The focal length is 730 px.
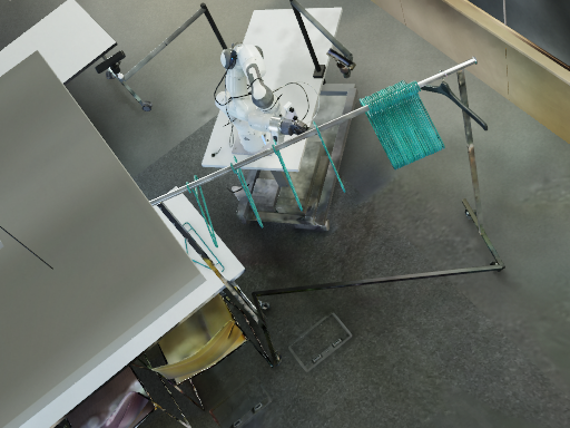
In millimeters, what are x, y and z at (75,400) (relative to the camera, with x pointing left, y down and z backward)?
(1068, 949, -3703)

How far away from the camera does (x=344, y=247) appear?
4.55m

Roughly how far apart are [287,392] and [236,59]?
189.5 cm

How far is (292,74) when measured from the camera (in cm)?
438.2

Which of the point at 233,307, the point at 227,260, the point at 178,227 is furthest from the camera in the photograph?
the point at 233,307

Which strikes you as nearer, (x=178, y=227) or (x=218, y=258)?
(x=178, y=227)

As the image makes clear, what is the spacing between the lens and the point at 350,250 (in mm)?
4527

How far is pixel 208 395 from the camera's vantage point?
4.31m

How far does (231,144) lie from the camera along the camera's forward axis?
4.25m

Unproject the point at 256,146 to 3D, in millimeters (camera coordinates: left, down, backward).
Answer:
(161, -382, -4123)

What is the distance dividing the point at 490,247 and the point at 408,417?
104.3 centimetres

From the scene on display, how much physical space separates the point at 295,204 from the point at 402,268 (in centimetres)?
77.0

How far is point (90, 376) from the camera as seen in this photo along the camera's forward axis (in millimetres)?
3750

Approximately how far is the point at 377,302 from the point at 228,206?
1.29 metres

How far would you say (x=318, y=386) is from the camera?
4.14 metres

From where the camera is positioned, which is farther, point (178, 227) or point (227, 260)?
point (227, 260)

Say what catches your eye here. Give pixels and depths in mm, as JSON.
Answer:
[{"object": "yellow chair", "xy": [202, 337], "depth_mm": 4060}, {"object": "metal clothing rack", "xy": [178, 225], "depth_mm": 3242}]

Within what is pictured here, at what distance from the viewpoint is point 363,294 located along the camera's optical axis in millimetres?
4346
